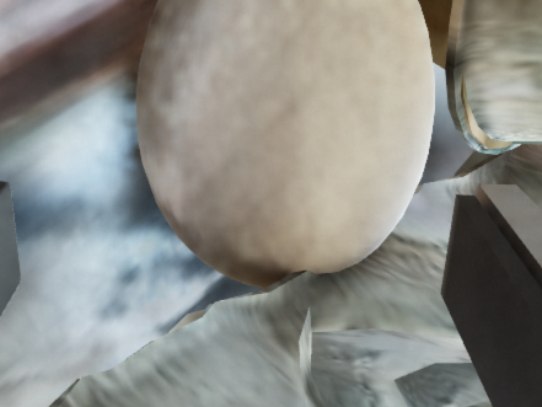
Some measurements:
forward gap from the jaw tips along the approach axis to the spot at pixel (502, 3) ... 2.3 centimeters
tool-frame up/down offset to the spot at pixel (334, 396) ... Down by 5.1 centimeters
lateral correction for the spot at pixel (502, 3) ... Right
depth of the spot at pixel (334, 396) ... 14.0 centimeters
the spot at pixel (334, 396) left or right of hand ... Right
